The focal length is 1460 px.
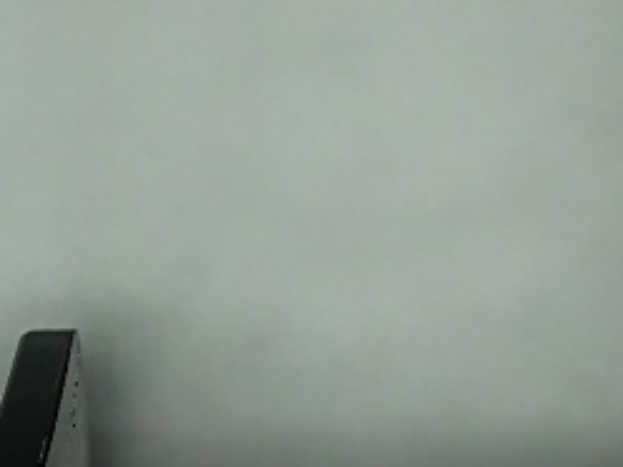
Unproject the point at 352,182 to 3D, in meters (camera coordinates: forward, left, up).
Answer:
(0.196, -0.006, 0.007)

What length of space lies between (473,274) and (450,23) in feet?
0.113

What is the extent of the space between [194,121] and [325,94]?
18mm

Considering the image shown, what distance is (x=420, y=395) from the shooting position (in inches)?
7.59

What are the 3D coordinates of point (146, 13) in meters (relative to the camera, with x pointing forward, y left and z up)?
(0.198, 0.022, 0.030)

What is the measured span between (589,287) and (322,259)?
0.117 ft

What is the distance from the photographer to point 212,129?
197 mm

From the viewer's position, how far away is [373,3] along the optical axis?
19.9cm

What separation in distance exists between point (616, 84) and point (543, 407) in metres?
0.045

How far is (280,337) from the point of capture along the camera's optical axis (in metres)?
0.194

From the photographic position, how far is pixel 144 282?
0.637 feet

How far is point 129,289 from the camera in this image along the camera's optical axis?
7.64 inches

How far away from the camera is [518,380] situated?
7.60 inches

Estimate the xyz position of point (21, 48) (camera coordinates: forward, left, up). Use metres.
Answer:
(0.197, 0.039, 0.025)

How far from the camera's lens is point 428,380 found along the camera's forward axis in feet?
0.634

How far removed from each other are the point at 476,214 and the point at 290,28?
0.117ft

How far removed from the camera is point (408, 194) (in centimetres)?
19.6
